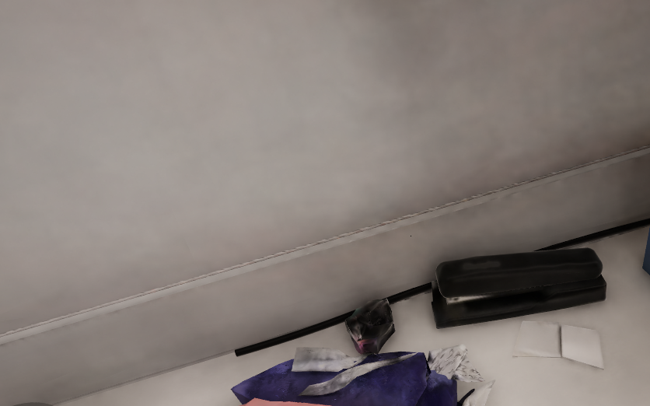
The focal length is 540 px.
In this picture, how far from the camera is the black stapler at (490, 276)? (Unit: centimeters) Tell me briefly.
50.5cm.
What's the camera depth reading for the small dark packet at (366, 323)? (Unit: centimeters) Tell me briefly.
Maybe 51.0cm.
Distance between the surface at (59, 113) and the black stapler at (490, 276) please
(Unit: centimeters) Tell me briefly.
About 39.4cm.
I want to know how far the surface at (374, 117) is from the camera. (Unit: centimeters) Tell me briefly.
That's 46.9cm.
